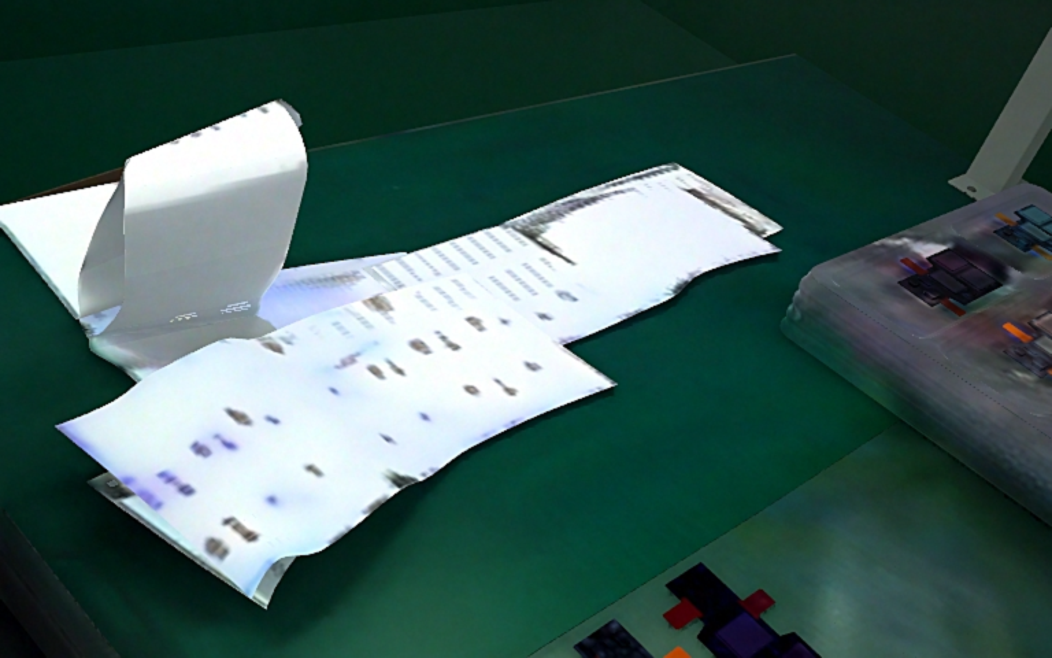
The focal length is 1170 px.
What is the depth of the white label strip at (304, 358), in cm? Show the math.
True size: about 20.4 cm
Endpoints: (167, 142), (392, 496)
Size in the image = sqrt((392 - 167)^2 + (496 - 142)^2) = 419 px
Depth = focal length * true size / size in the image = 1170 * 20.4 / 419 = 57.0 cm
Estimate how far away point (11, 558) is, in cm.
46.8
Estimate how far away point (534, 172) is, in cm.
90.9
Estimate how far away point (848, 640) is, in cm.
61.1
